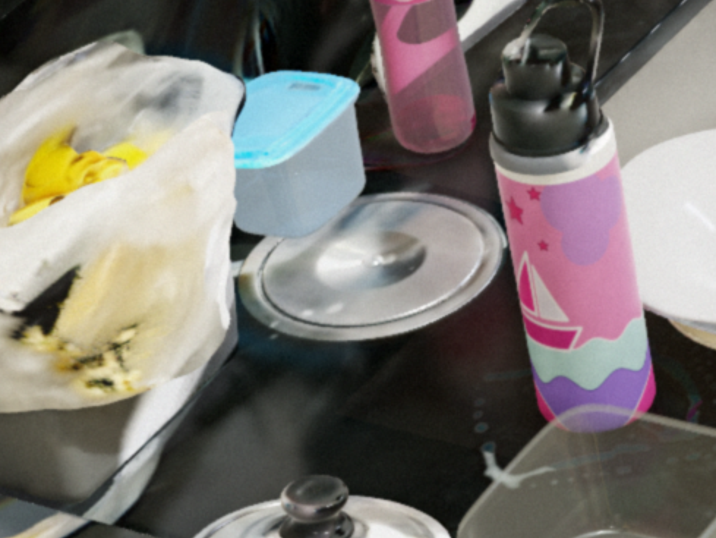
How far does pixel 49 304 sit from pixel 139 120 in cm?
26.2

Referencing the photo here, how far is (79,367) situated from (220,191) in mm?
143

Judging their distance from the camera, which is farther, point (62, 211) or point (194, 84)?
point (194, 84)

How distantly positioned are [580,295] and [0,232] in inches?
13.42

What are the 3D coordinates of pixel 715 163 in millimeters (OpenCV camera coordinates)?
(225, -66, 2694)

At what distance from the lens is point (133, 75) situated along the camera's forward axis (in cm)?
273.3

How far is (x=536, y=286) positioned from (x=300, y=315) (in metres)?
0.252

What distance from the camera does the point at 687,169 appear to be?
2.691 meters

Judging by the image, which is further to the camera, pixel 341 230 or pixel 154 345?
pixel 341 230

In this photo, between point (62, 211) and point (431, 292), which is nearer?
point (62, 211)

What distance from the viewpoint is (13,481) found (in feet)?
8.522

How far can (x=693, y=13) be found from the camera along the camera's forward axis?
300.7 centimetres

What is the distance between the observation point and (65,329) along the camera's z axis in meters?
2.508

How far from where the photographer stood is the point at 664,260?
2609 mm

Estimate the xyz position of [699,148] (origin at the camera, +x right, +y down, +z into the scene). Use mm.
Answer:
(215, -76, 2707)

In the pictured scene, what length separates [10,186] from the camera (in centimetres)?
265.3

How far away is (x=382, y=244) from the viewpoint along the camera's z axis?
2785 mm
